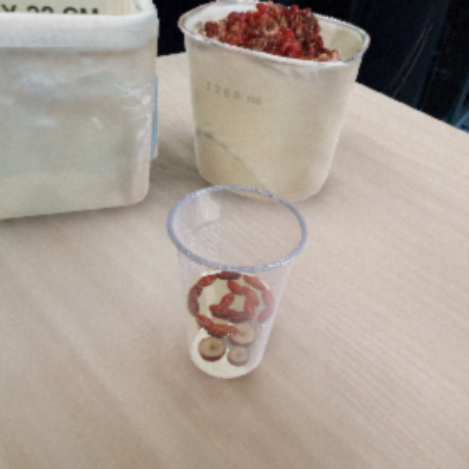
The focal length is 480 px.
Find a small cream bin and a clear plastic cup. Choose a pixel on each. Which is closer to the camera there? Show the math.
Small cream bin: pixel (277, 124), depth: about 37.6 cm
Clear plastic cup: pixel (237, 310), depth: about 23.8 cm
Compare the depths: 23.8 < 37.6
Closer to the camera: clear plastic cup
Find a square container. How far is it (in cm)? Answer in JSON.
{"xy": [61, 128], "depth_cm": 32.7}
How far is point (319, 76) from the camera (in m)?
0.35
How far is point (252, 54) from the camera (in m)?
0.34
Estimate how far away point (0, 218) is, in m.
0.36
